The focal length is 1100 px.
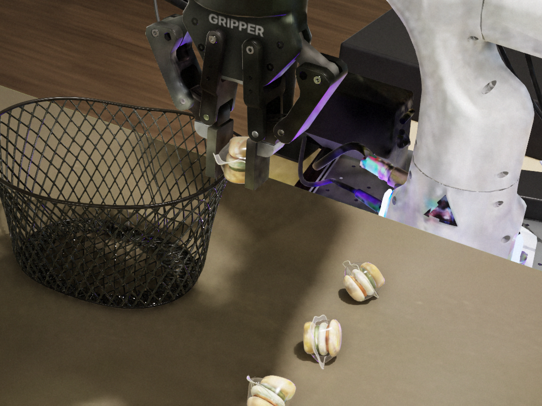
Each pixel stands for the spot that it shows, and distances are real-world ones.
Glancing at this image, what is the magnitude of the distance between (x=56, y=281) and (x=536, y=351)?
38.0 cm

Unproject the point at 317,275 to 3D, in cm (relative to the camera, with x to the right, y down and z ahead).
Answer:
(3.9, 6.1, 92.0)

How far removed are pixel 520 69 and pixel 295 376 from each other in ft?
3.046

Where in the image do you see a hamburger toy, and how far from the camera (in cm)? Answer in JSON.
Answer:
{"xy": [369, 277], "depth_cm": 88.0}

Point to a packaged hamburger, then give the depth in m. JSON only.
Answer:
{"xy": [320, 337], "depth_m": 0.808}

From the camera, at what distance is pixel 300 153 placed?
1.454 m

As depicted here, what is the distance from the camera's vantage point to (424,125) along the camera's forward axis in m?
1.088

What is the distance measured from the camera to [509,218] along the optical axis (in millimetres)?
1124

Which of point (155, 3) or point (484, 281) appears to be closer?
point (484, 281)

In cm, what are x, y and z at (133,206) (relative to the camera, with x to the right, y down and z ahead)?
(-9.6, 0.3, 77.8)

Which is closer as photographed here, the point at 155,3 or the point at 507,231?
the point at 507,231

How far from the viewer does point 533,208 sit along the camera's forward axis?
1370mm

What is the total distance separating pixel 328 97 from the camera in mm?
689

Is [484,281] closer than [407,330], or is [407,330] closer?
[407,330]

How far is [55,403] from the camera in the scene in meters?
0.756

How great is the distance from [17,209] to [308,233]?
27.2cm

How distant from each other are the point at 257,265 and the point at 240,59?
0.277 m

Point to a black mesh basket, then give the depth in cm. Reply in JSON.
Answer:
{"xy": [212, 215], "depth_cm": 86.0}

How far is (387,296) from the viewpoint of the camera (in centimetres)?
90.3

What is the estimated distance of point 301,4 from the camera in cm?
66.1
